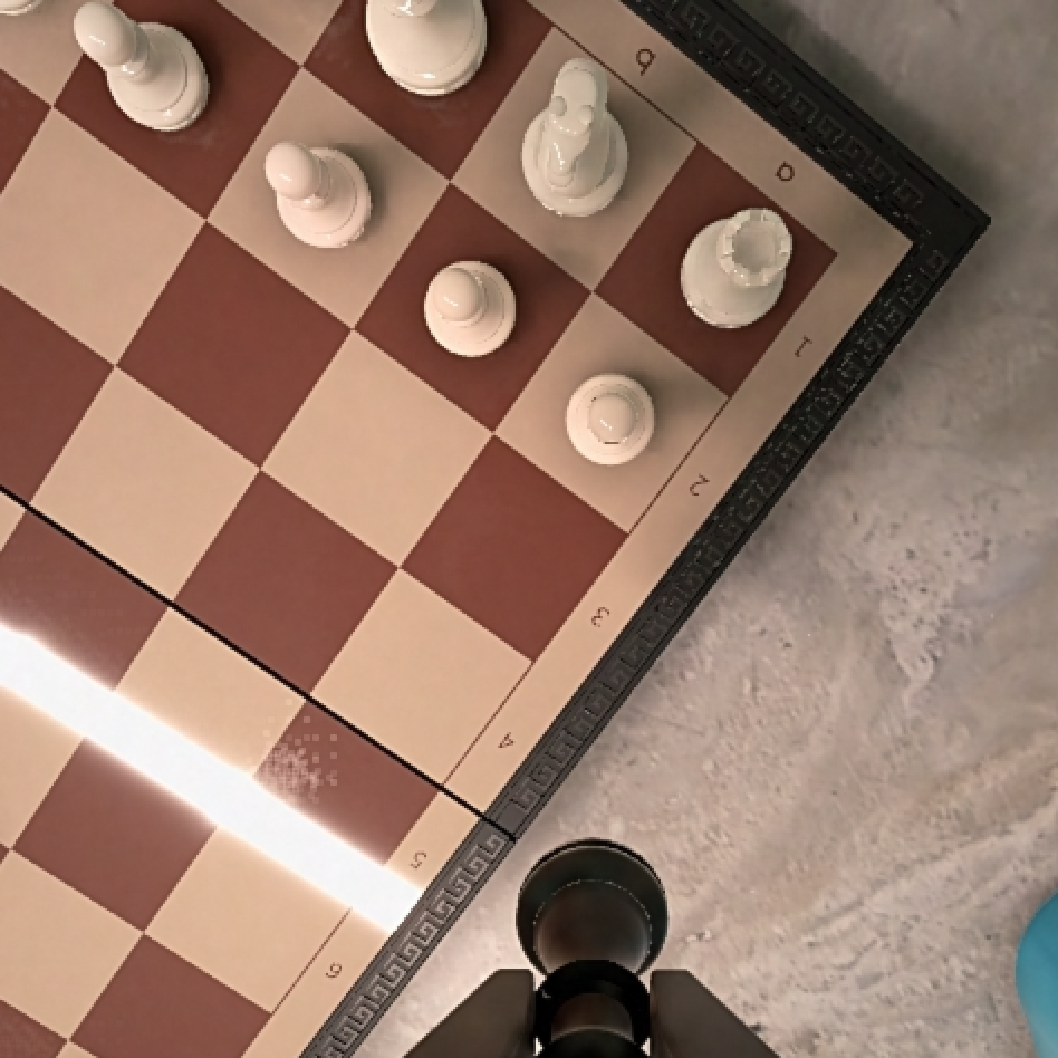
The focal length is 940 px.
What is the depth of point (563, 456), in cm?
17.5
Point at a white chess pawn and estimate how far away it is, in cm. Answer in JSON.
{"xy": [152, 90], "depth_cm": 15.4}
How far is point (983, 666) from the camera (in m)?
0.201
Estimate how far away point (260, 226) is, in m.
0.167
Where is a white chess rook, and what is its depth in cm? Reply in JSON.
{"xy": [733, 277], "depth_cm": 14.4}
